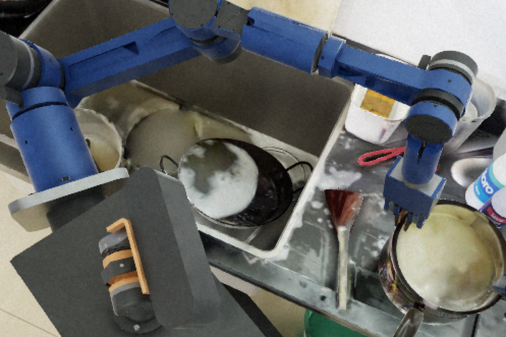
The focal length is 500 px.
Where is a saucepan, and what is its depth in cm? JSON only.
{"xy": [443, 259], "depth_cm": 95.2}
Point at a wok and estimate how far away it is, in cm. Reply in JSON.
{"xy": [218, 174], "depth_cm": 142.1}
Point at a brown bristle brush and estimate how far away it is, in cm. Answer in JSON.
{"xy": [335, 201], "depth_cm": 108.4}
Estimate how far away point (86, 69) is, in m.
0.795
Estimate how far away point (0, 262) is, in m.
1.883
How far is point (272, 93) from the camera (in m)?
1.382
